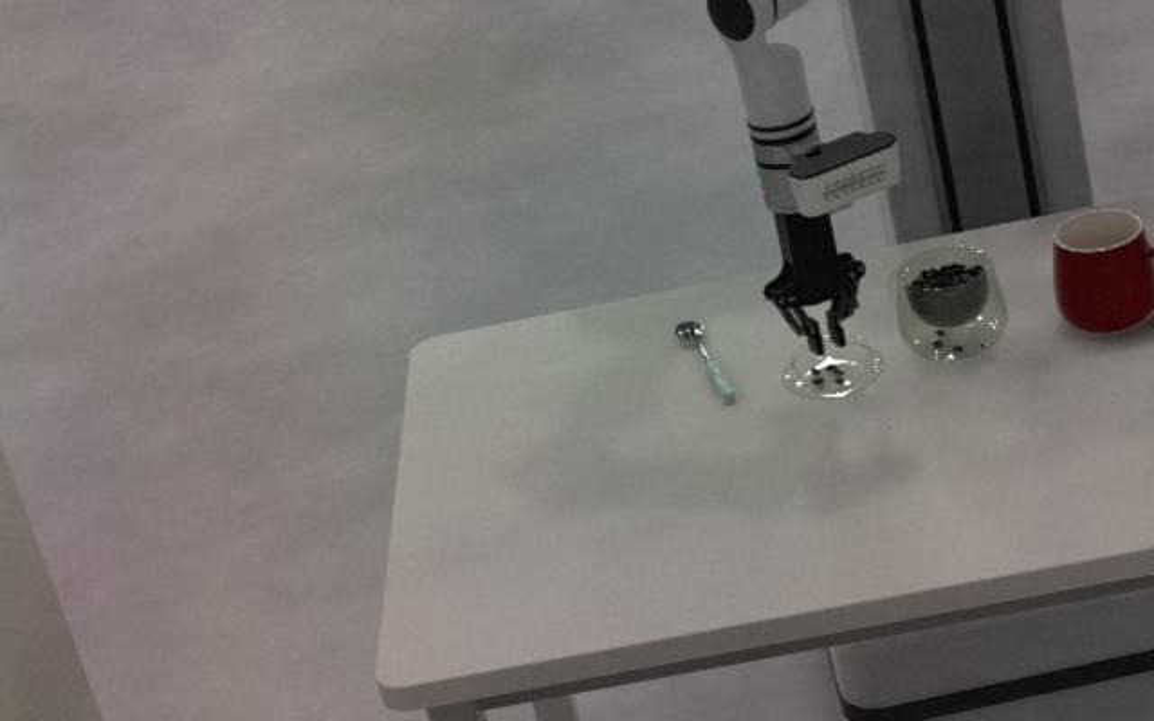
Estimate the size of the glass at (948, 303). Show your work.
Real size ≈ 9.5 cm
Edge pixels: (898, 318), (1002, 289)
Size in pixels = √((1002 - 898)² + (318 - 289)²) = 108 px
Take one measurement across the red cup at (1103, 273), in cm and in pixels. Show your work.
Real size ≈ 11.6 cm
Edge pixels: (1103, 209), (1103, 333)
Size in pixels = 333 - 209 = 124 px
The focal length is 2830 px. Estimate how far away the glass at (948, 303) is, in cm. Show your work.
Distance = focal length · real size / size in pixels = 2830 · 9.5 / 108 = 248.9 cm
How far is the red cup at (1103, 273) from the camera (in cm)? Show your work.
Distance = focal length · real size / size in pixels = 2830 · 11.6 / 124 = 264.7 cm
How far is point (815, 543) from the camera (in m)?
2.307
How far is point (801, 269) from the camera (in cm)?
244.7
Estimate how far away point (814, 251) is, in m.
2.446
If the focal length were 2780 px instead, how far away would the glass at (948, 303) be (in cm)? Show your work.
Distance = focal length · real size / size in pixels = 2780 · 9.5 / 108 = 244.5 cm
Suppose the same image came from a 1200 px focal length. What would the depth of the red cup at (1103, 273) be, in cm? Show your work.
Distance = focal length · real size / size in pixels = 1200 · 11.6 / 124 = 112.3 cm
